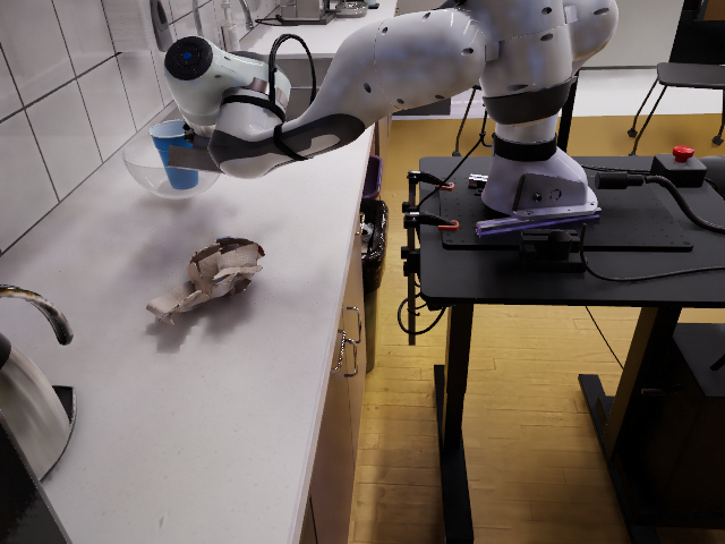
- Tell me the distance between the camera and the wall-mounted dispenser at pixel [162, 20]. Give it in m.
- 1.42 m or so.
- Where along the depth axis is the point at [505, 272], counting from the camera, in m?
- It's 1.01 m away.
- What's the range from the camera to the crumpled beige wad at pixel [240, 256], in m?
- Looks like 0.85 m.
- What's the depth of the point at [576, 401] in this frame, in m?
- 1.83 m or so.
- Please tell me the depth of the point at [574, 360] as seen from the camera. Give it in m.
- About 1.98 m.
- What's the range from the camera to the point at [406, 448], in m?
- Roughly 1.70 m from the viewpoint.
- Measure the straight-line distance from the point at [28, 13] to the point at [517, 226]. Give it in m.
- Best guess: 1.02 m.
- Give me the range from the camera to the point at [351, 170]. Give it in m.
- It's 1.28 m away.
